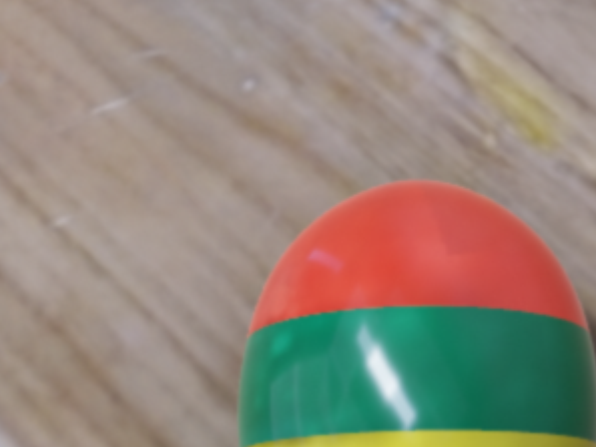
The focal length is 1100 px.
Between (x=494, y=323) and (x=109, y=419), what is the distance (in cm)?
8.9

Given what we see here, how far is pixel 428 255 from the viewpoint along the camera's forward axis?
15.6 cm

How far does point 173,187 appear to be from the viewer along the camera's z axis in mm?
231

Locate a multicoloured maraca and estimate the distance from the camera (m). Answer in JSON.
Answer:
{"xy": [464, 413], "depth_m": 0.147}

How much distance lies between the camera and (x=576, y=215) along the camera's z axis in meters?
0.22

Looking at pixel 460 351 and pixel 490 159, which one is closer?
pixel 460 351

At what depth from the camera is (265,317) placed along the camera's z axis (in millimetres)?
167

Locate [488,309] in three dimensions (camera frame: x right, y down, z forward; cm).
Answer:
(2.7, 1.2, 15.2)

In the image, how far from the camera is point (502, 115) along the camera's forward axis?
0.23 m

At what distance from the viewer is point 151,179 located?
233mm

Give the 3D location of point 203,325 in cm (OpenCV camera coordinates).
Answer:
(-1.8, 2.0, 21.7)

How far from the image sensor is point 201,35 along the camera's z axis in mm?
247

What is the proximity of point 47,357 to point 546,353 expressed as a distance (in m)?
0.11

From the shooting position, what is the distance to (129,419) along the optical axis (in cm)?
21.1

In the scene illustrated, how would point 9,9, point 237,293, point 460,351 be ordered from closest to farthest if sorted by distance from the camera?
point 460,351
point 237,293
point 9,9

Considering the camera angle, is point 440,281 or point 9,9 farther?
point 9,9

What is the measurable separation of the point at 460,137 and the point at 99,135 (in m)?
0.08

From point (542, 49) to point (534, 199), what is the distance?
37 mm
